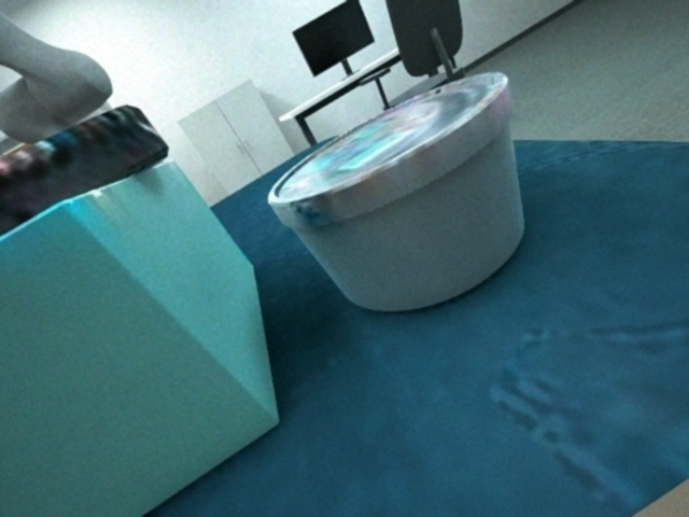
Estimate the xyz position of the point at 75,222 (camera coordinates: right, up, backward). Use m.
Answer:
(-0.067, 0.009, -0.082)

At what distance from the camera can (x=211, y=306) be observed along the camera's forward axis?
130mm

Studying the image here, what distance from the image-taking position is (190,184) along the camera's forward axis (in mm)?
231

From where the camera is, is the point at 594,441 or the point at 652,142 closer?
the point at 594,441

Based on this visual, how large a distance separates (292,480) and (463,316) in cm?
8.0

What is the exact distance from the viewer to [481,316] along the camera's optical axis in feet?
0.391

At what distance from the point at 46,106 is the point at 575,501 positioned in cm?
96.3

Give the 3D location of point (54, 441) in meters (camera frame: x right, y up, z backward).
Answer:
(-0.087, -0.055, -0.099)

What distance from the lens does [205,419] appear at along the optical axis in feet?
0.368

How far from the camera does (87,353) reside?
0.307 feet

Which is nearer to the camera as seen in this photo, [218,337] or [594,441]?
[594,441]

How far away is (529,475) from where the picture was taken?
7.6 cm

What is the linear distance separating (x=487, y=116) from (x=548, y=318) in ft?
0.218

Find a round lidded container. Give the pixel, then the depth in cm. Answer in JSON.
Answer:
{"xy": [457, 257], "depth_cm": 12.0}

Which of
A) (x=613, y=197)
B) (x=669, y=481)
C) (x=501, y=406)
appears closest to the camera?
(x=669, y=481)

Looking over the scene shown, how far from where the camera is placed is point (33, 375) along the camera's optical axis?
9.1 centimetres

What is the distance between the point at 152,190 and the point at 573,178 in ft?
0.651

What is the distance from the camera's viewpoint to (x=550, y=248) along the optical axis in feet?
0.426
